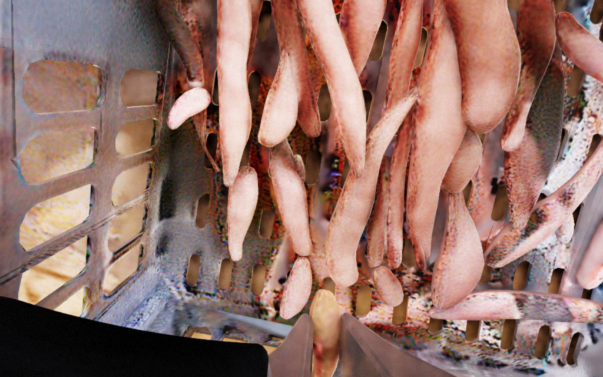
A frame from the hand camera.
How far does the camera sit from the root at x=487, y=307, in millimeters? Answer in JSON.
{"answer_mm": 252}
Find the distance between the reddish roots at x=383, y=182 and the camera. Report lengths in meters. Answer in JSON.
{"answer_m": 0.225}
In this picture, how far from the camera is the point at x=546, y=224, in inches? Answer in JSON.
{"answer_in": 8.8}
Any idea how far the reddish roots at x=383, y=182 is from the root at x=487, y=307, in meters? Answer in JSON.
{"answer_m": 0.107}
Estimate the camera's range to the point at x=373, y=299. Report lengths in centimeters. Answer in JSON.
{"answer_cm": 27.1}
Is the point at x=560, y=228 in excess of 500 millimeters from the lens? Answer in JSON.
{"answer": false}
